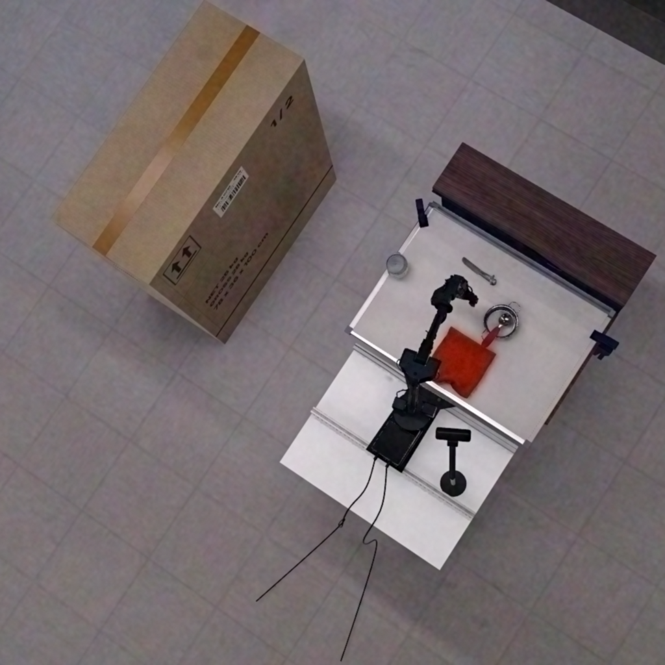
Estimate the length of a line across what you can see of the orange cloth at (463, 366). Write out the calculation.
Physical span: about 15.7 cm
Edges: (435, 349), (481, 378)
Span in the image = sqrt((481 - 435)^2 + (378 - 349)^2) = 54 px
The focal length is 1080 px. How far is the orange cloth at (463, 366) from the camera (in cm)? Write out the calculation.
Depth = focal length * physical span / span in the image = 1080 * 15.7 / 54 = 314.0 cm
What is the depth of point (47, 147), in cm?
423.8
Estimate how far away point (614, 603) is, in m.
3.689
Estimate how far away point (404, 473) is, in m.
3.118
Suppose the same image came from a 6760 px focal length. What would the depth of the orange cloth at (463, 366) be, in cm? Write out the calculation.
Depth = focal length * physical span / span in the image = 6760 * 15.7 / 54 = 1965.4 cm
